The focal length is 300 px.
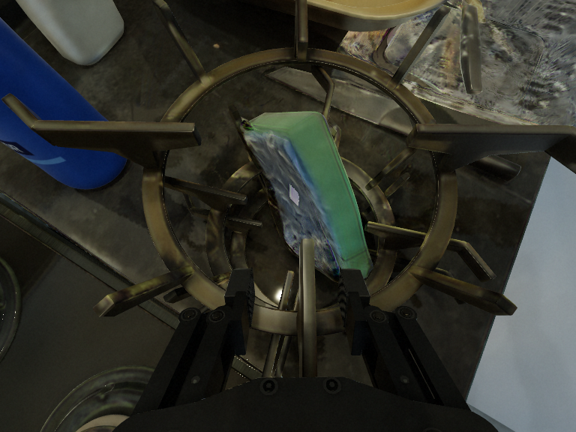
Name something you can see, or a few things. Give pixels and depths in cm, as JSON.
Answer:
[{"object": "burner grate", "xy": [389, 234], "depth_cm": 17.9}]

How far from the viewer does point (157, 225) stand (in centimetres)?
16.7

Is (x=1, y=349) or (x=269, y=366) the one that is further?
(x=1, y=349)

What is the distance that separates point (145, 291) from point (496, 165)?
11.55 inches

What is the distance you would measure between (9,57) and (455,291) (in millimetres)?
261

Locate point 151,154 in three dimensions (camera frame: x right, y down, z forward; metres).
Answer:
(-0.073, -0.033, 0.161)

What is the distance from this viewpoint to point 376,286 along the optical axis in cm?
20.0

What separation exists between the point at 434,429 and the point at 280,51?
216mm

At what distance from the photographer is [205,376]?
85mm

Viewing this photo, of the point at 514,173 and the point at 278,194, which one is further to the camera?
the point at 514,173

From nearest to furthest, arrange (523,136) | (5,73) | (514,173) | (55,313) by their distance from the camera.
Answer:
(523,136)
(5,73)
(514,173)
(55,313)

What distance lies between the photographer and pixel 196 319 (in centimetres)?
10.3

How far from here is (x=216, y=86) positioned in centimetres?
19.8

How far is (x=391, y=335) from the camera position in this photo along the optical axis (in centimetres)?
9.7

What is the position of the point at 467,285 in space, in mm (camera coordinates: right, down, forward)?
(79, 31, 133)

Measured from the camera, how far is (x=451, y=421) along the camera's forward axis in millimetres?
71

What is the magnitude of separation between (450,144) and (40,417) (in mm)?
376

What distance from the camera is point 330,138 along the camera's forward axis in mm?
157
